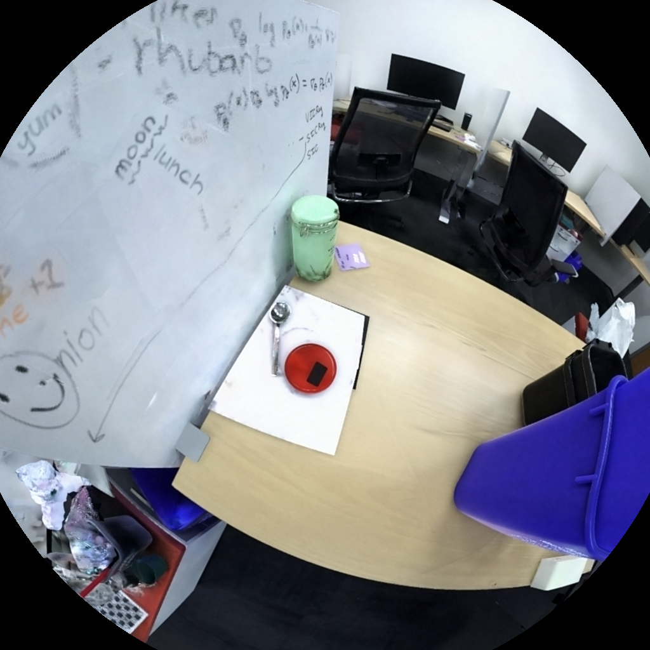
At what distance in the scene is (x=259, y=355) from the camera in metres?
0.45

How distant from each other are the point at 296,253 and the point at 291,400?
0.28 m

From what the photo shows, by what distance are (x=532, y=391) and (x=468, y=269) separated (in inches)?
52.14

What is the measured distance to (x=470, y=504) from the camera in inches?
10.96

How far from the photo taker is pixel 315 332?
19.07 inches

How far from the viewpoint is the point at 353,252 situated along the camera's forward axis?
0.59m

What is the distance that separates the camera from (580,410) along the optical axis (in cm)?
17.1

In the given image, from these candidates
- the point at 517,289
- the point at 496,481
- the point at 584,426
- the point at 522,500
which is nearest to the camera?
the point at 584,426

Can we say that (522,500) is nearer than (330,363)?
Yes

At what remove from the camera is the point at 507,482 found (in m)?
0.22

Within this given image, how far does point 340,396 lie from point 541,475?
33.8 cm

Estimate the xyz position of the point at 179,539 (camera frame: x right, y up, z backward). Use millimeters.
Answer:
(-390, -577, -420)

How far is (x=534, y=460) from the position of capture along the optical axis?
204 mm

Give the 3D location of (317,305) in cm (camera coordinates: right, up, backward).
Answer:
(-1.5, 4.0, -51.4)

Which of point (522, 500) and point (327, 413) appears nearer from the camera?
point (522, 500)

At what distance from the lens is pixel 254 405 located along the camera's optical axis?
0.41 meters

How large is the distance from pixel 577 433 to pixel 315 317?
0.47m
